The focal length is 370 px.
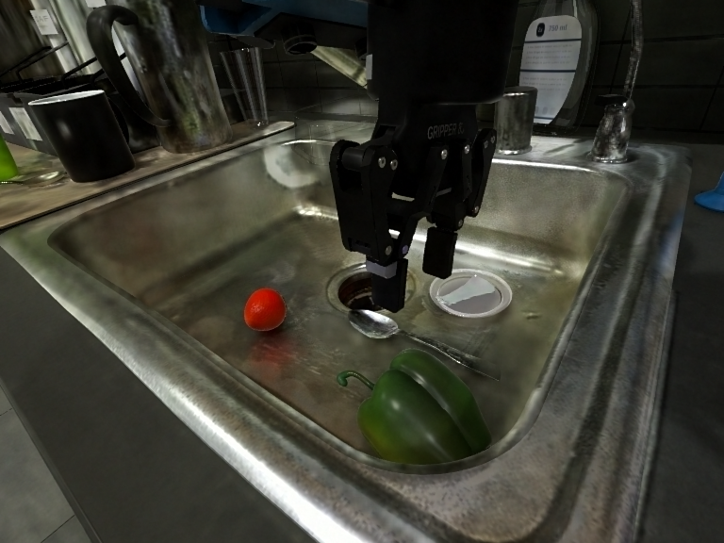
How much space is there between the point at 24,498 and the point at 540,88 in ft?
5.109

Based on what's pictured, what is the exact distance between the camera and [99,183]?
1.611 feet

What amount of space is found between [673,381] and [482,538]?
11.5 centimetres

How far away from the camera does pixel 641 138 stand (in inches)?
17.14

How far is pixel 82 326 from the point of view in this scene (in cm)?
24.5

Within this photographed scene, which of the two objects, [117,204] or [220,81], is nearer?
[117,204]

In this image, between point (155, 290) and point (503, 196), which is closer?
point (503, 196)

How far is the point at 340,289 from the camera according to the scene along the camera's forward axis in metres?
0.497

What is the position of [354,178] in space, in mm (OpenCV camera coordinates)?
(-4, -48, 193)

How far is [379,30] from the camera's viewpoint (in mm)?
178

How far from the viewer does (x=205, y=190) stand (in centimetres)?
52.1

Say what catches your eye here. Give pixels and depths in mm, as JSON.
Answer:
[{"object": "small water tap", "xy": [614, 130], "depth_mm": 364}, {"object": "red fruit", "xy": [266, 307], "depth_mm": 391}, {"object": "spoon", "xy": [363, 322], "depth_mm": 407}, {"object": "green bell pepper", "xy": [435, 414], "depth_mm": 231}]

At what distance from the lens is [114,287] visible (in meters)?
0.282

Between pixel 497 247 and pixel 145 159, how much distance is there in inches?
20.90

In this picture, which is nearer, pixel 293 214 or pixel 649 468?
pixel 649 468

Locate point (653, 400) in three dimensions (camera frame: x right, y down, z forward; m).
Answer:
(0.124, 0.055, 0.159)

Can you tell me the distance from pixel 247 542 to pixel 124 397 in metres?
0.106

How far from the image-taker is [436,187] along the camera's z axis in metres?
0.207
